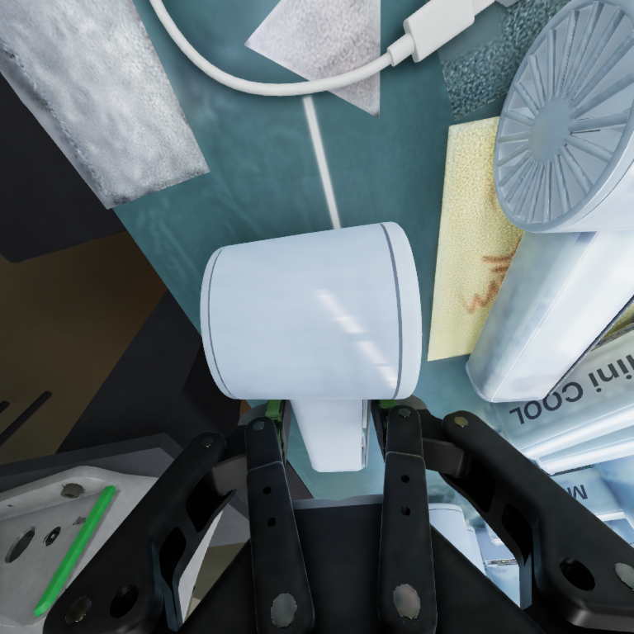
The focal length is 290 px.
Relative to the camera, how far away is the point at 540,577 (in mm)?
66

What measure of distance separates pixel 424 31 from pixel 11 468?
39.2cm

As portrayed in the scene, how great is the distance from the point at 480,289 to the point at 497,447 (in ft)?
0.257

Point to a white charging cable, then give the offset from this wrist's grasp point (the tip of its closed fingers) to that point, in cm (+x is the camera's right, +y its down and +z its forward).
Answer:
[340, 82], offset (0.1, -10.5, -6.7)

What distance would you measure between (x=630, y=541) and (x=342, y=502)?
0.316 m

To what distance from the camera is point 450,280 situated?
13.9 centimetres

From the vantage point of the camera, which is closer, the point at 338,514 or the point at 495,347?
the point at 338,514

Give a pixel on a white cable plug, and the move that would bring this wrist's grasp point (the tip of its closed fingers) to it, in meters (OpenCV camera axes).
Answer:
[442,21], offset (0.029, -0.115, -0.077)

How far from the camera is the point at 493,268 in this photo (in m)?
0.136

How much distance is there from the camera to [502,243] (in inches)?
5.06

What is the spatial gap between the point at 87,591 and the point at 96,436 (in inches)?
12.63

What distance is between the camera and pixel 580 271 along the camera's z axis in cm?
9.5

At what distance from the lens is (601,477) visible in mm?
235

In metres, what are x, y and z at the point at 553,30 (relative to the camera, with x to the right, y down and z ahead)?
(0.061, -0.074, 0.075)

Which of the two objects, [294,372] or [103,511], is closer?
[294,372]

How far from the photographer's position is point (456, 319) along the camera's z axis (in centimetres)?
15.4

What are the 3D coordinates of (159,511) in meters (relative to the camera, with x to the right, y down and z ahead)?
(-0.046, 0.057, 0.085)

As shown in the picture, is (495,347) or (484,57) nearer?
(484,57)

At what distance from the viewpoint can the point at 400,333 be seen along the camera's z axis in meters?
0.073
